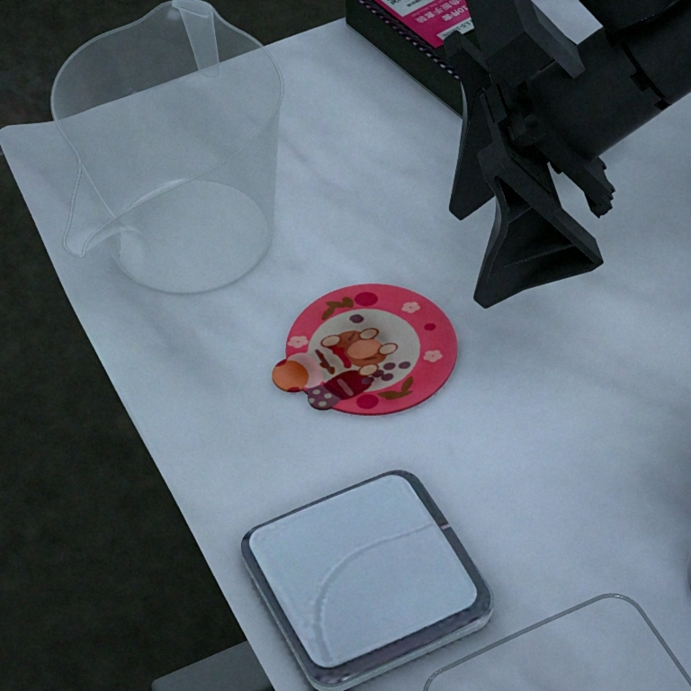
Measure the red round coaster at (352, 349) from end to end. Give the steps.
Real span ≈ 11.3 cm
Opposite edges: (287, 338), (455, 360)
Span in pixels = √((455 - 287)² + (360 - 338)²) = 169 px
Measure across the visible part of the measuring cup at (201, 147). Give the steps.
Real span ≈ 13.8 cm
Opposite edges: (61, 136), (277, 153)
Span in pixels = √((277 - 61)² + (153 - 136)²) = 217 px
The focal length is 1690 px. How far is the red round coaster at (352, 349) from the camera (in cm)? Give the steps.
Distance from the camera = focal length × real span / span in pixels = 1690 × 11.3 / 169 = 113.0 cm
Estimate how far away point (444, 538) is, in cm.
99.6
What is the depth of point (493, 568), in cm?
101.4
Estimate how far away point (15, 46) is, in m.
2.417
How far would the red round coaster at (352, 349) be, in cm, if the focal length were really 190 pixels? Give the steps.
Distance from the camera = focal length × real span / span in pixels = 190 × 11.3 / 169 = 12.7 cm
